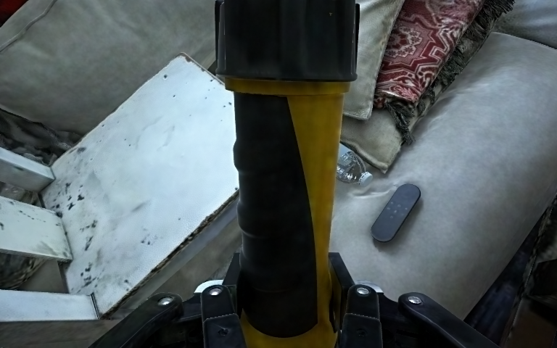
[request] Need the vertical delta between the gripper's pointing axis and the point at (362, 117) in end-effector coordinates. In m, please.
[reply] 0.105 m up
[request] How far forward is the point at (362, 117), measured from the fingertips along where the gripper points, in m?
[reply] 0.356 m
[request] How do I get my jaws over to the point at (190, 188)? Need all three directions. In m, please.
[reply] 0.103 m to the left, 0.016 m up, 0.149 m forward
[request] Let me know the depth of the point at (30, 205). In m, please.
[reply] 0.329 m
[request] Looking at the image, how far left or right of the fingertips is the point at (30, 205), in m?
[reply] 0.303 m to the left
[request] Please say if the point at (362, 117) is on the left or right of the tool.
[reply] right
